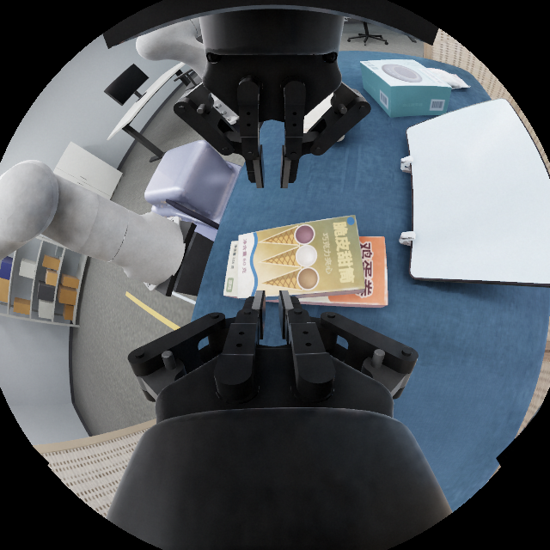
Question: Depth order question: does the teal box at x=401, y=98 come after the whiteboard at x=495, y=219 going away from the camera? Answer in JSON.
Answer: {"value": true}

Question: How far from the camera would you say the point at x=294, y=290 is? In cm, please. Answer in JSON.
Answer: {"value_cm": 22.1}

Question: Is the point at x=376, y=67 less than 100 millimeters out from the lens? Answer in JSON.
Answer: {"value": false}

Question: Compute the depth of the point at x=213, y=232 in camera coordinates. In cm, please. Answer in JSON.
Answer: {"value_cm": 65.5}

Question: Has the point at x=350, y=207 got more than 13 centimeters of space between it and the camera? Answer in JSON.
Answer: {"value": true}

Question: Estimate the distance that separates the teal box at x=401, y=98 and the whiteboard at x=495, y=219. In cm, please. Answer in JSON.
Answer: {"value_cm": 32.7}

